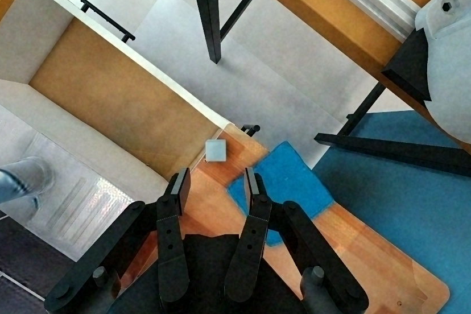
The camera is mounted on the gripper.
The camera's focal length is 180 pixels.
<question>teleop check: sideways distance from claw to the surface at (141, 129) (centimeters)? No need to be exact. Answer in JSON. Use signs: + is left.</question>
<answer>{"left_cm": 15}</answer>
<question>How much should the claw move across and up or down to aim at the surface at (350, 241) (centimeters)? No need to be exact. Answer in JSON. Use signs: + is left and down.</question>
<answer>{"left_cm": -18, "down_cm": 13}</answer>
<question>Robot: what's my move to the surface at (395, 238) in my own frame, on all axes (centimeters)? No need to be exact. Answer in JSON. Use signs: + is left and down and forward.</question>
<answer>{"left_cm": -34, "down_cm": 22, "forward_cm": 10}</answer>
